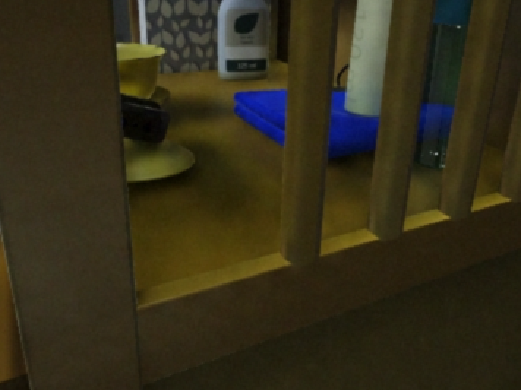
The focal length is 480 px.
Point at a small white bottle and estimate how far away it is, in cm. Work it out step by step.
Pixel: (252, 25)
Edge pixels: (218, 37), (268, 37)
Span in the image = 268 − 218 = 50 px
True span ≈ 6.1 cm
Distance from the camera = focal length × true span ÷ span in the image = 480 × 6.1 ÷ 50 = 58.6 cm
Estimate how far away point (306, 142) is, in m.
0.189
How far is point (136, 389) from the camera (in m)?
0.190
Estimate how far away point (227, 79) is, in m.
0.585
